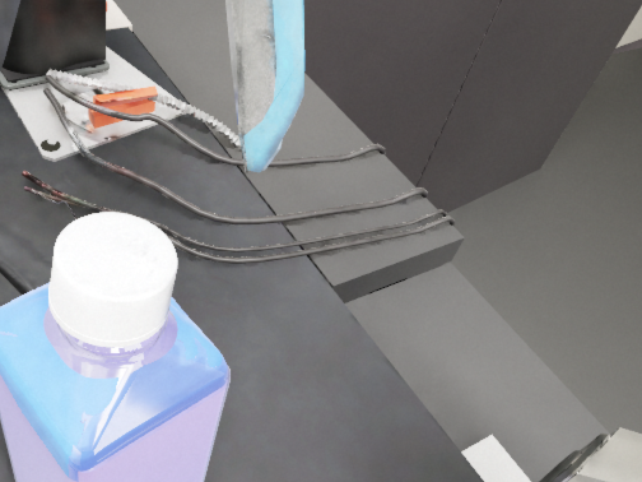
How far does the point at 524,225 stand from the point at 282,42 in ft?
5.529

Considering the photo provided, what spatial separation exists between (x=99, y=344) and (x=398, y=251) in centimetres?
34.9

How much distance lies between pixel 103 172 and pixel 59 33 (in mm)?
129

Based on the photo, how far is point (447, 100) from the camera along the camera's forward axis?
1.349m

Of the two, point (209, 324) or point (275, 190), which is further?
point (275, 190)

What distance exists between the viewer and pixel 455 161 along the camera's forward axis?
1569mm

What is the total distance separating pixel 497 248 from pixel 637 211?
0.512m

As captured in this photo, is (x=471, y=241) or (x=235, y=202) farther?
(x=471, y=241)

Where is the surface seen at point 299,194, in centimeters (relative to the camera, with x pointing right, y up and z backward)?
(-1.8, 3.7, -55.4)

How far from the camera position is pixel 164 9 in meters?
0.708

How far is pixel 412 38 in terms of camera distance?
3.705ft

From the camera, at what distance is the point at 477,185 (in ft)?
5.769

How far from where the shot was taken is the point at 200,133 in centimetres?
57.0

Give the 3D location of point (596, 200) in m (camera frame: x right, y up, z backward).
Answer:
(0.755, 0.106, -1.949)

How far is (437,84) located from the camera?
1.283 m

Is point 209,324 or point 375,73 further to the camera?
point 375,73

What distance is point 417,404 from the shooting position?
1.410 feet
